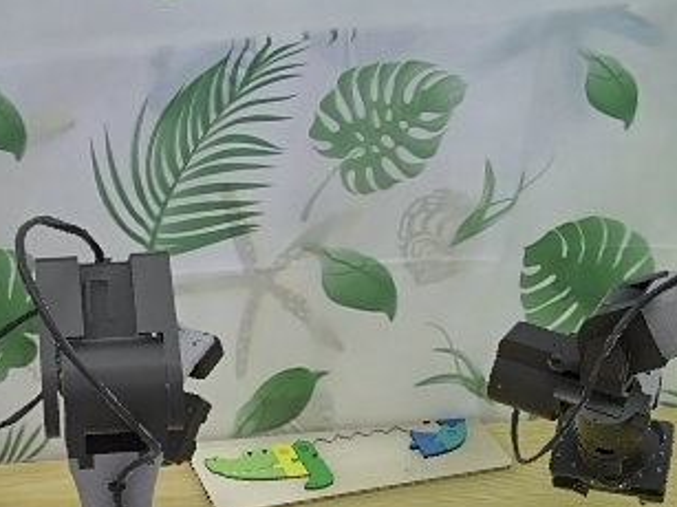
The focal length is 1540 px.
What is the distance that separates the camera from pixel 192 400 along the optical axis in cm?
136.8

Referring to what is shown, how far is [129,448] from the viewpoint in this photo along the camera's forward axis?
1.00m

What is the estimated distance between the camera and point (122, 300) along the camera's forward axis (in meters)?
1.04

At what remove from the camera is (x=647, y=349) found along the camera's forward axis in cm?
123.1

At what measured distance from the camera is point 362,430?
1663 mm

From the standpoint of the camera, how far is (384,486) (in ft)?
5.16

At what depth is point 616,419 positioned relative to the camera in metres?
1.27

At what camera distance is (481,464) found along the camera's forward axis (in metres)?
1.62

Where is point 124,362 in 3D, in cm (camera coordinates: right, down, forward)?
(-13.7, 7.0, 98.0)

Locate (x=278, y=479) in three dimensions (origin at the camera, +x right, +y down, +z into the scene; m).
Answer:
(-0.061, 0.232, 1.573)
